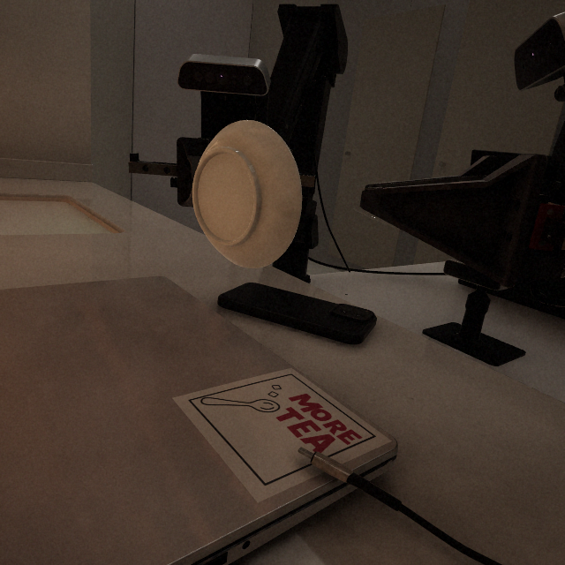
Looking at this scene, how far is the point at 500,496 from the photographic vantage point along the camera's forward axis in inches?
9.67

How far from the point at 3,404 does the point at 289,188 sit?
19.8cm

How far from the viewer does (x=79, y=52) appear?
1.26 meters

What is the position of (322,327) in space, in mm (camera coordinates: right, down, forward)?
(39, 43, 426)

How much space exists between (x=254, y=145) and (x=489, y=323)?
55.6cm

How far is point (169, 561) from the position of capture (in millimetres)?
160

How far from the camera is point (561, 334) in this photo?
67.9cm

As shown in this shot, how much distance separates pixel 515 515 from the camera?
0.23 m

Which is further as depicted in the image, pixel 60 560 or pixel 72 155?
pixel 72 155

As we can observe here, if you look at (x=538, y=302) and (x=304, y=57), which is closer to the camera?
(x=304, y=57)

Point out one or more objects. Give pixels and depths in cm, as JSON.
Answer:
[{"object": "black phone", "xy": [290, 310], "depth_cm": 45.8}, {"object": "black charging cable", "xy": [356, 480], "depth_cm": 20.4}, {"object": "small white dish", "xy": [246, 186], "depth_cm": 27.6}]

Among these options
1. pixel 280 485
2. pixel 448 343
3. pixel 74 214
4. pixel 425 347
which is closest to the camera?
pixel 280 485

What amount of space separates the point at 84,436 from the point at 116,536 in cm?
6.4

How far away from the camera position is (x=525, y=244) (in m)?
0.20

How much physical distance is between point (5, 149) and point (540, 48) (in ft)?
4.51

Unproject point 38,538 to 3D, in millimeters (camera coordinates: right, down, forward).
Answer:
(-90, 94, 162)

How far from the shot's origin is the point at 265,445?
0.744 ft

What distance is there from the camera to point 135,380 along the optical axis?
0.885ft
